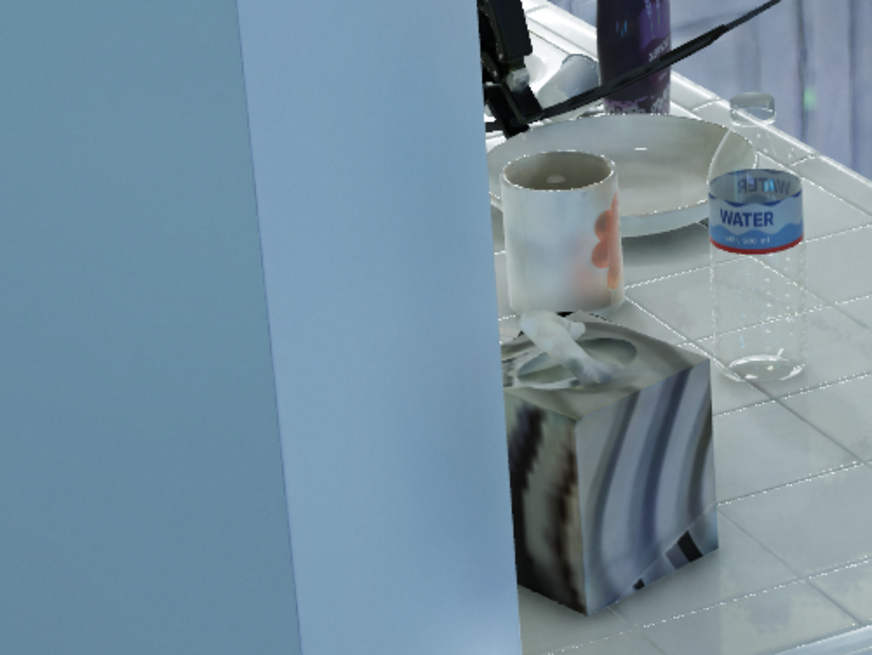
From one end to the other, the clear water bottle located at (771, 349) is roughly 0.18 metres.
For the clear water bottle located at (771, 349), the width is 0.06 metres.
